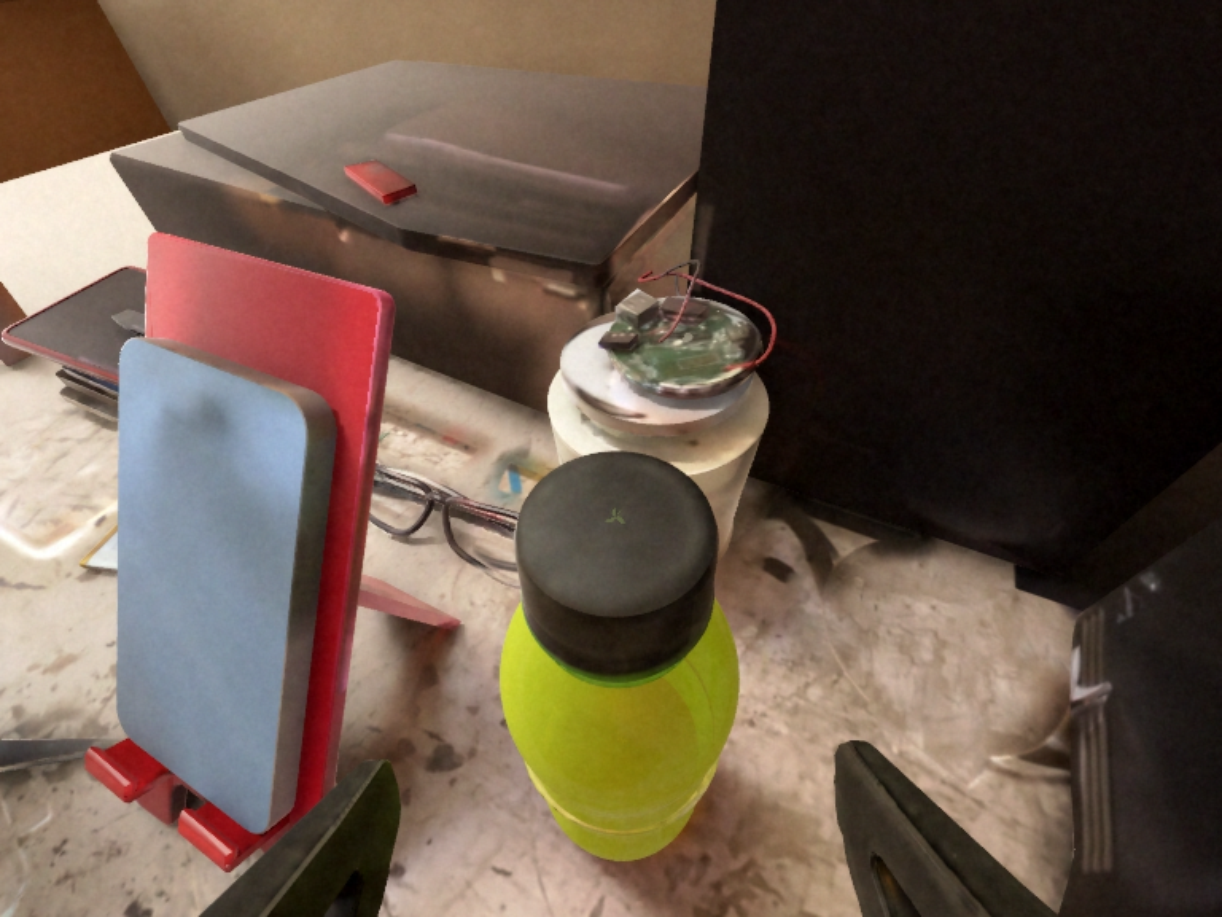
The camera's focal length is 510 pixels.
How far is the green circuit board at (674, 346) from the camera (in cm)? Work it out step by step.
True size ≈ 6.1 cm
Endpoints: (602, 335), (758, 359)
Apparent size = √((758 - 602)² + (359 - 335)²) = 158 px
Depth = focal length × true size / apparent size = 510 × 6.1 / 158 = 19.7 cm
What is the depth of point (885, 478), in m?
0.258
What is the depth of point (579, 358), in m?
0.213
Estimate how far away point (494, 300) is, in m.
0.292
